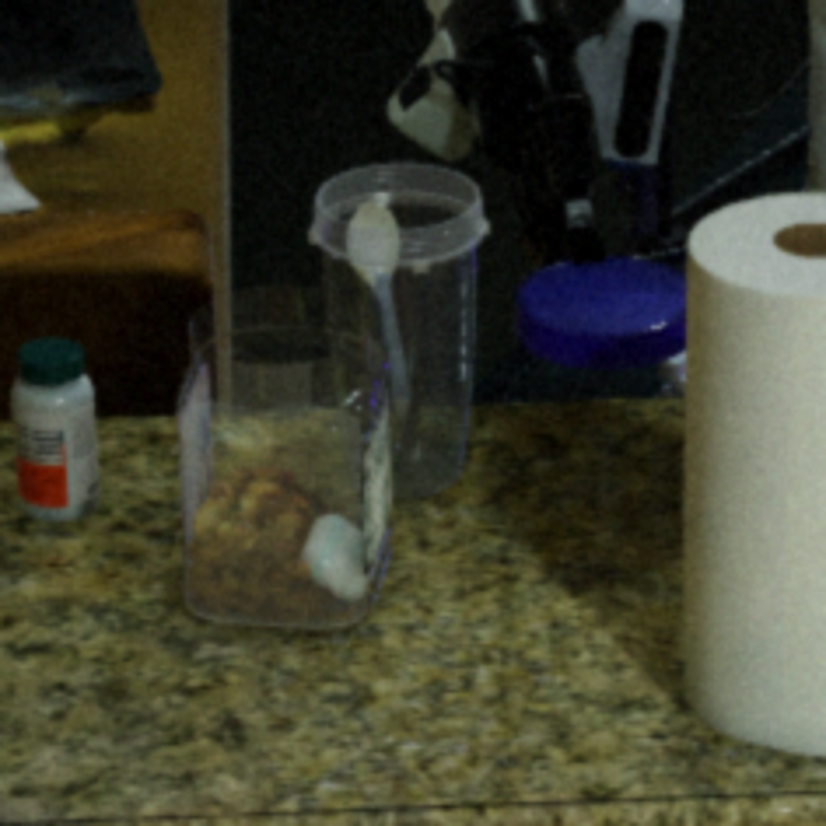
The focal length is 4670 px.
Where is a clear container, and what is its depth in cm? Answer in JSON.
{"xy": [323, 502], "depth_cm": 268.4}
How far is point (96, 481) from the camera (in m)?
2.856
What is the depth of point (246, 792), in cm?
257.4
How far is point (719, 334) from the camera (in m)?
2.508
